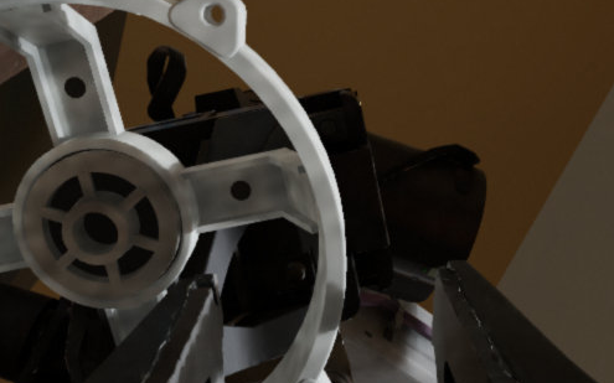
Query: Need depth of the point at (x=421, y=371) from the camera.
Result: 37.7 cm
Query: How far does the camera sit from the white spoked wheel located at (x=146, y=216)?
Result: 12.7 cm
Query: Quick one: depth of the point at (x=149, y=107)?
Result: 22.9 cm
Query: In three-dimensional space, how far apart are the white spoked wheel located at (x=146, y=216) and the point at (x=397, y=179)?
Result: 16.7 cm
